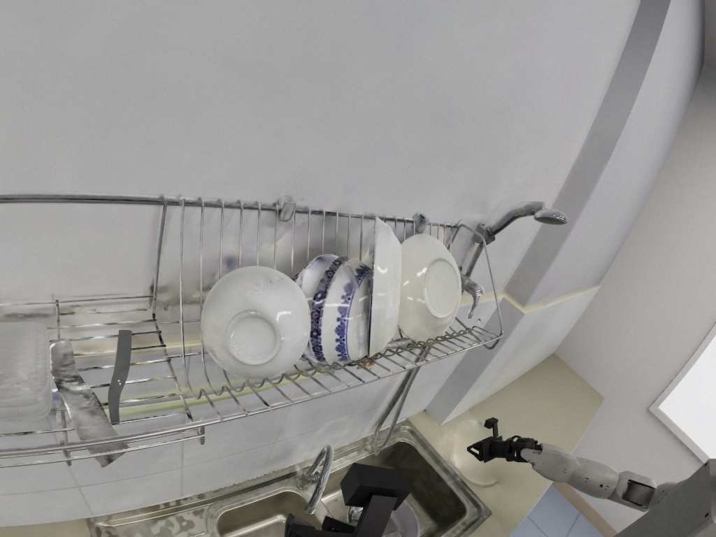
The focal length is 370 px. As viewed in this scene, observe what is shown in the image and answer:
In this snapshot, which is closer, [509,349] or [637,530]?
[637,530]

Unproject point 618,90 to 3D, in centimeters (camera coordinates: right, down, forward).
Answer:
(81.4, -55.6, 85.4)

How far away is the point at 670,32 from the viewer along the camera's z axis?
0.752 meters

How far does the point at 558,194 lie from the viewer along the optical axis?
104.9 cm

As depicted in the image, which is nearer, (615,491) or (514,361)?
(615,491)

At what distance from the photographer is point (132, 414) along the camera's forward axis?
1.508 feet

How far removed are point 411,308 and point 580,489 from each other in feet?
2.720

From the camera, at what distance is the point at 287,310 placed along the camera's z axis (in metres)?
0.388

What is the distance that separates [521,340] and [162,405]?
1.278 metres

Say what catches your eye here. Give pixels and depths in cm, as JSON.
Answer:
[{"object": "yellow towel rail", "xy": [134, 409], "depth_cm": 46.3}, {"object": "wire dish rack", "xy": [280, 210], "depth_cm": 47.8}, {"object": "chrome tap spout", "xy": [317, 493], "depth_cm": 70.0}, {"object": "dark grey utensil", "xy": [121, 356], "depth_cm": 35.7}, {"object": "white bowl", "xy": [273, 326], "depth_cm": 36.9}, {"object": "white deep plate", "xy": [387, 277], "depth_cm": 44.4}]

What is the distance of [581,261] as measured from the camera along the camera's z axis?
1.357 meters

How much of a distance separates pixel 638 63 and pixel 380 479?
1292 mm

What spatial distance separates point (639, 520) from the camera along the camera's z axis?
41.2 cm

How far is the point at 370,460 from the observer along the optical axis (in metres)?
1.192

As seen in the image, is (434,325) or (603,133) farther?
(603,133)

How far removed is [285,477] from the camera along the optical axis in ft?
3.155

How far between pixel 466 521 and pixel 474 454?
26.1 cm

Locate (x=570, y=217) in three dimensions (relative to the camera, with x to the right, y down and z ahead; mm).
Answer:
(670, -162, 1023)
